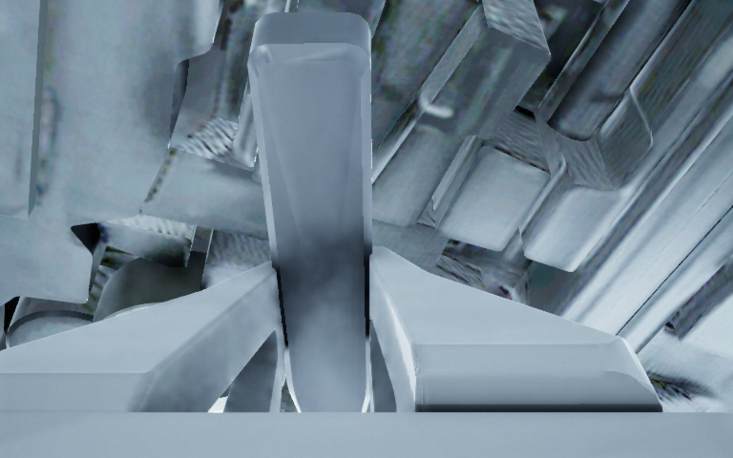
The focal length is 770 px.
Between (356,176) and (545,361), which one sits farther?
(356,176)

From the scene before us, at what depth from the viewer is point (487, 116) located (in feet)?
0.484

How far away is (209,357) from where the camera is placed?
3.29 inches

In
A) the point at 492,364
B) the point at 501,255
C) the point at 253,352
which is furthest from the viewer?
the point at 501,255

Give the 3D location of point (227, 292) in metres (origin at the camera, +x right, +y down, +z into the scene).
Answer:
(-0.019, 0.009, 0.104)

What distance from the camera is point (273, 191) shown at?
0.371 ft

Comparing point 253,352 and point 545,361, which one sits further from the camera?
point 253,352

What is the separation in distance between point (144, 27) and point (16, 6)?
2.1 centimetres

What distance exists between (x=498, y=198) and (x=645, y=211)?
0.031 meters

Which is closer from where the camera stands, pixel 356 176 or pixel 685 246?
pixel 356 176

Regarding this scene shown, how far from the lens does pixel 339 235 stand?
11.9 cm

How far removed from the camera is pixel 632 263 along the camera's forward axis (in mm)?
169

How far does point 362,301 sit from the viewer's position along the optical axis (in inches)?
5.13

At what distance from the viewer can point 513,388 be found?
6.1cm

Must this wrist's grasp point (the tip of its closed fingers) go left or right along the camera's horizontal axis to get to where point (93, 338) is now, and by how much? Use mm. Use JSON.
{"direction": "left", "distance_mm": 20}

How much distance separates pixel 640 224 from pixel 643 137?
1.9 centimetres

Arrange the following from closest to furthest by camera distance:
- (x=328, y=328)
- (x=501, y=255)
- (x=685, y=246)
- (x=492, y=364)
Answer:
(x=492, y=364) → (x=328, y=328) → (x=685, y=246) → (x=501, y=255)

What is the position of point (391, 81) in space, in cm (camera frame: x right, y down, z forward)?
(0.5, -2.9, 15.3)

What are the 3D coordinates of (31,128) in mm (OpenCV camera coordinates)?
(-63, -19, 145)

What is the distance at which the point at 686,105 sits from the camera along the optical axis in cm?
14.5

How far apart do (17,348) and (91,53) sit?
0.266 feet

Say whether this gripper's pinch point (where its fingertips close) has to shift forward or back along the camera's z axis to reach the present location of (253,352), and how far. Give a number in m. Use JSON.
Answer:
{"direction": "back", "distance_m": 0.033}

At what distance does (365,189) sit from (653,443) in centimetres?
6.4

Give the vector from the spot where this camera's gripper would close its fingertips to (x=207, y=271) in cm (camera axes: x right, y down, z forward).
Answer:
(-3.0, 0.0, 3.7)

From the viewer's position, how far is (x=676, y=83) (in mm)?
145

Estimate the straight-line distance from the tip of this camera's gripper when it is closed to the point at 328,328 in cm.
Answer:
0.9

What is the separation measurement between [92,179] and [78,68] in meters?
0.027
